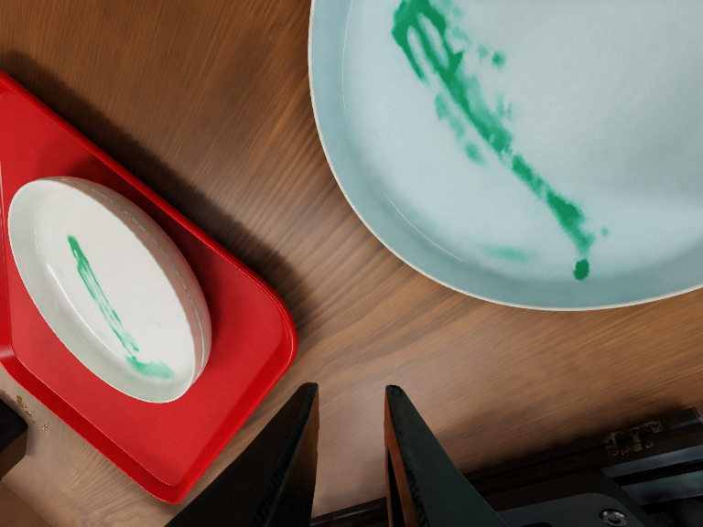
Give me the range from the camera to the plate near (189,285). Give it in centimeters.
Somewhere near 22.4 centimeters.
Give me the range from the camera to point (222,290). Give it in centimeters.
Somewhere near 24.5 centimeters.
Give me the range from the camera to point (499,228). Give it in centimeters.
Somewhere near 15.6 centimeters.
